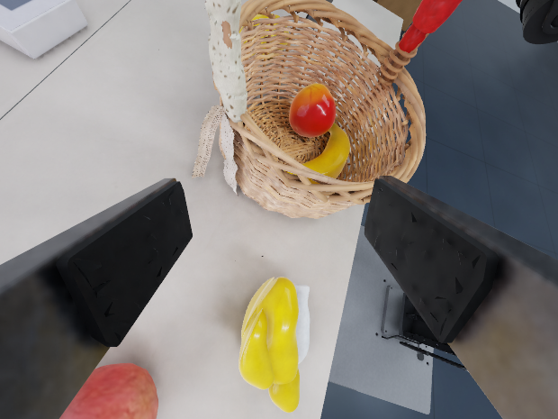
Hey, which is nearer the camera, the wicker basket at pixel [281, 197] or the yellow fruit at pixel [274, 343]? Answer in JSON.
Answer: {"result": "yellow fruit"}
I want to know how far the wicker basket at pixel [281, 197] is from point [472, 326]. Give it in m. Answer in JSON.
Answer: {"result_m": 0.145}
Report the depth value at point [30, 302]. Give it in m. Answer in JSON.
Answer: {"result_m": 0.030}
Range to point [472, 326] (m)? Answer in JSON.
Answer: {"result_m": 0.039}
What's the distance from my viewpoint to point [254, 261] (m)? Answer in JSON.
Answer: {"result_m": 0.222}
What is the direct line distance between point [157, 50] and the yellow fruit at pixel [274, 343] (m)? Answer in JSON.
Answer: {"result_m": 0.364}
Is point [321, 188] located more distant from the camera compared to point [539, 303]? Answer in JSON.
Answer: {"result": true}
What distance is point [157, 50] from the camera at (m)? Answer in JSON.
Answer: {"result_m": 0.267}
